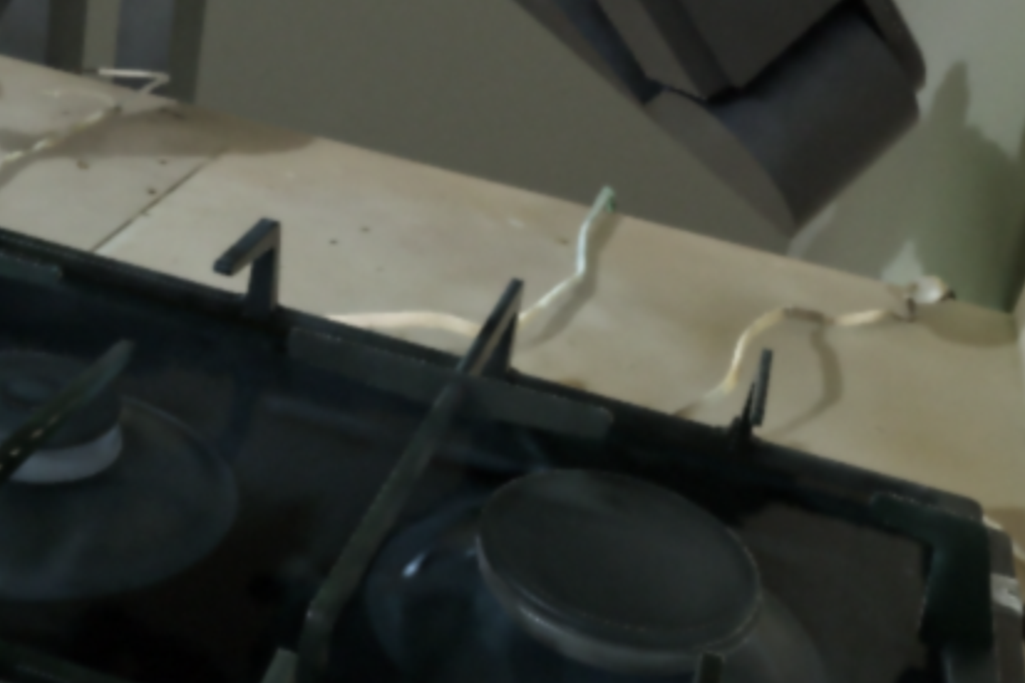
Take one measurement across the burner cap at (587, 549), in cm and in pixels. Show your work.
True size ≈ 9.1 cm
Endpoints: (482, 514), (756, 606)
Apparent size = √((756 − 482)² + (606 − 514)²) = 289 px
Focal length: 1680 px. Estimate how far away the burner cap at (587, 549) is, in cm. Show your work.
Distance from the camera = focal length × true size ÷ apparent size = 1680 × 9.1 ÷ 289 = 52.9 cm
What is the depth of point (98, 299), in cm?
70.9
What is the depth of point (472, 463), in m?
0.641
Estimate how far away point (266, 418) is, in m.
0.643
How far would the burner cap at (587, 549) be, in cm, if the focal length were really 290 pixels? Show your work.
Distance from the camera = focal length × true size ÷ apparent size = 290 × 9.1 ÷ 289 = 9.1 cm
